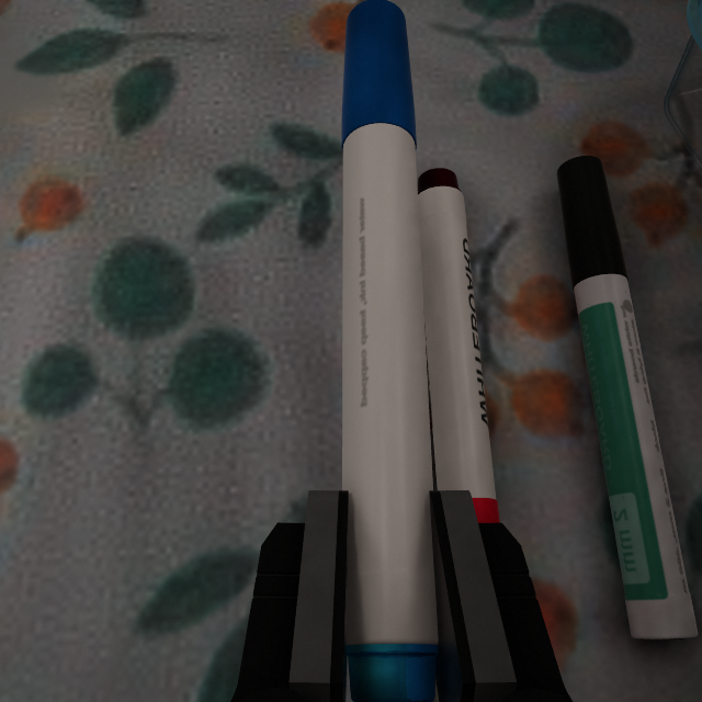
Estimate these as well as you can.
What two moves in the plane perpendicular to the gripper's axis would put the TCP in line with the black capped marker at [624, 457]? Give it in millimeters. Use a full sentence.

In the gripper's own frame, pointing the fingers straight at the black capped marker at [624, 457] calls for a shift of 68 millimeters to the right and 32 millimeters down.

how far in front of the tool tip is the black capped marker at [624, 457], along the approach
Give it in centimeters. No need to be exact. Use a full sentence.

Along the gripper's pointing direction, the black capped marker at [624, 457] lies ahead of the fingertips by 7 centimeters.

